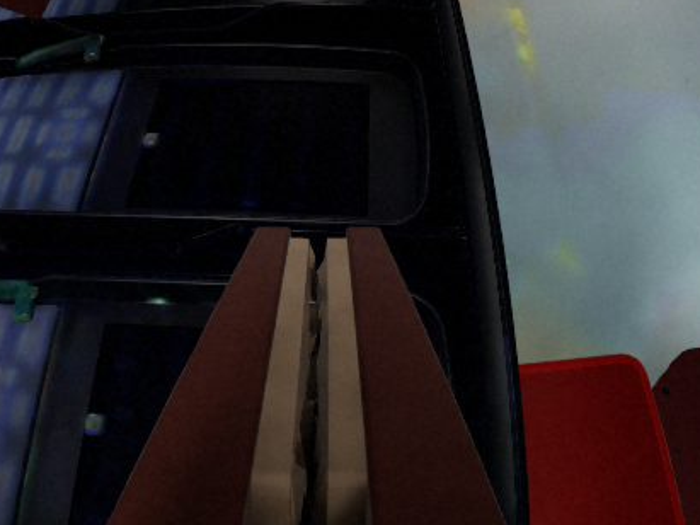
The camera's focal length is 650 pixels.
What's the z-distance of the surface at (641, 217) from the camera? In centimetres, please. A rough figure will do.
134

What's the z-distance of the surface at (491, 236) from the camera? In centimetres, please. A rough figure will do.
11

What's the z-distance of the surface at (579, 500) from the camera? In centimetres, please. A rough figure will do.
58

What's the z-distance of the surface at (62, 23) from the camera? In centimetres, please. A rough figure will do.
15

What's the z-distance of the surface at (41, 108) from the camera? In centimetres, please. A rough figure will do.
14

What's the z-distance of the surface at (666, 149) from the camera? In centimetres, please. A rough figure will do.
147

